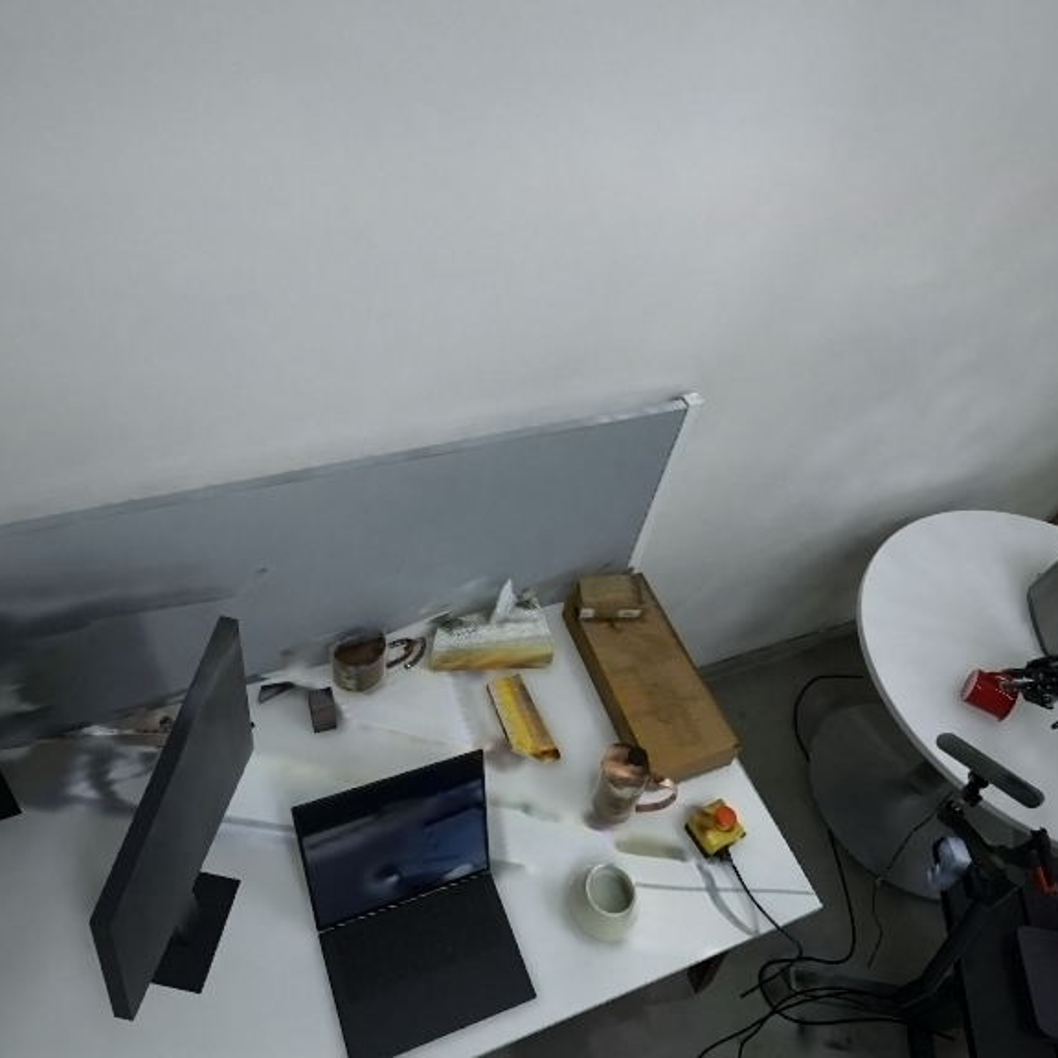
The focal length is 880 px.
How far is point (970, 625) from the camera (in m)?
2.055
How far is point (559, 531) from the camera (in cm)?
174.4
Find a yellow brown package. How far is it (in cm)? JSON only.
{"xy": [507, 704], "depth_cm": 177.1}
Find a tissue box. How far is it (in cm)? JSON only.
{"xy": [522, 621], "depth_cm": 183.7}
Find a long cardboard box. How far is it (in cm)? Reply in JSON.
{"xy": [667, 689], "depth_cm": 176.6}
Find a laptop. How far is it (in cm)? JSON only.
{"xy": [412, 970], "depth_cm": 144.6}
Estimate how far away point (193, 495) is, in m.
1.316
